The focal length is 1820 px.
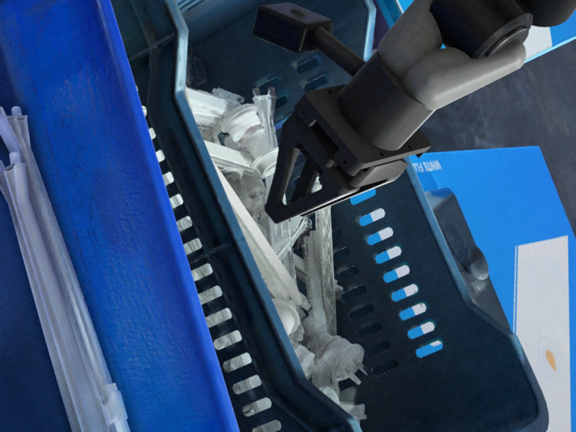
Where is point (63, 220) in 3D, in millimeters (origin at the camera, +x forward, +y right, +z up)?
(1207, -149, -3)

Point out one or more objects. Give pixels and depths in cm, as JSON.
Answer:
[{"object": "translucent white rod", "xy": [60, 338], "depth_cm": 116.2}]

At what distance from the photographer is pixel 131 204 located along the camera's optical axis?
1181mm

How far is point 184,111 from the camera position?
1410 mm

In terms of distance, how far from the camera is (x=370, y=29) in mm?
1679

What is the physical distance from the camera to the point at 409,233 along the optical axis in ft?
5.53

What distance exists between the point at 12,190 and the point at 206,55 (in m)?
0.60

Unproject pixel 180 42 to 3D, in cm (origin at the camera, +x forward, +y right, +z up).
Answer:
(140.1, -8.2, 13.3)

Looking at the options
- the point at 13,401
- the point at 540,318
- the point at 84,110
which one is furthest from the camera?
the point at 540,318

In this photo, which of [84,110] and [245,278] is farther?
[245,278]

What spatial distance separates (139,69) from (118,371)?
0.33 metres

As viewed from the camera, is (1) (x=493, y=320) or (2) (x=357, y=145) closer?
(2) (x=357, y=145)

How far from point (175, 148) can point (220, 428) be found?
1.141ft

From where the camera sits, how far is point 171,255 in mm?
1165

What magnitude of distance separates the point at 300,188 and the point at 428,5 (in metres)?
0.17

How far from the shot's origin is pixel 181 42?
1.40 meters

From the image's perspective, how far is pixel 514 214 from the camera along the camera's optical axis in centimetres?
203.7

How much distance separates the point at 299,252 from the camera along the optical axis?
1786mm
